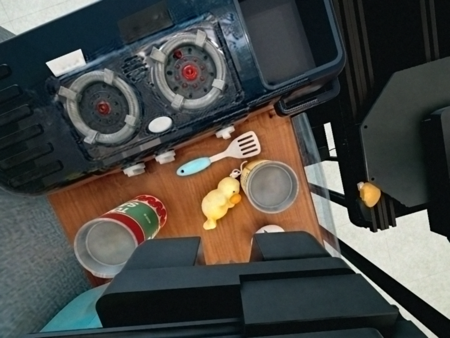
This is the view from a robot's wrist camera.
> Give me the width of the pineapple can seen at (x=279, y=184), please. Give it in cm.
Edge to edge, the pineapple can seen at (x=279, y=184) spans 7.2 cm.
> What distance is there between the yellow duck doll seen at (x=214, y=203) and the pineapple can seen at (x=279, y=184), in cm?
The yellow duck doll seen at (x=214, y=203) and the pineapple can seen at (x=279, y=184) sit about 8.8 cm from each other.
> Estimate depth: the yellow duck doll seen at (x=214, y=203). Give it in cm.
The yellow duck doll seen at (x=214, y=203) appears at a camera distance of 19.1 cm.
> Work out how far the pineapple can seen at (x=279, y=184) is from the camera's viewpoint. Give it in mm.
Along the camera's viewing axis, the pineapple can seen at (x=279, y=184) is 180 mm out.
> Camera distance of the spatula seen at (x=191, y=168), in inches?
The spatula seen at (x=191, y=168) lies at roughly 8.4 in from the camera.
